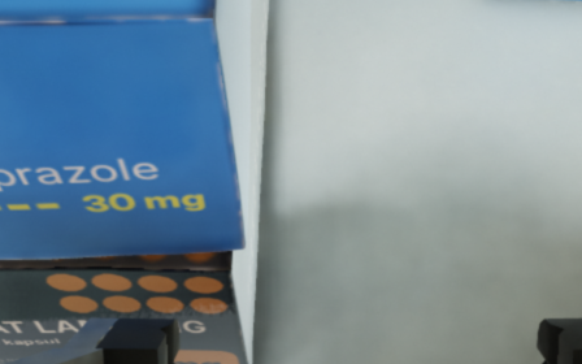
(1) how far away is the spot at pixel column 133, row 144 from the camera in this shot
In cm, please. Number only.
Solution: 11.7
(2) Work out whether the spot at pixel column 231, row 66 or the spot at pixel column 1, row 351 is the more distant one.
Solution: spot at pixel column 1, row 351
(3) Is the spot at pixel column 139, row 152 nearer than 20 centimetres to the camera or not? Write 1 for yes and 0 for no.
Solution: 1
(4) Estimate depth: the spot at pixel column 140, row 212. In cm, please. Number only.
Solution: 13.2
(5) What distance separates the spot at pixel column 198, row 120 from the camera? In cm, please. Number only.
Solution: 11.2
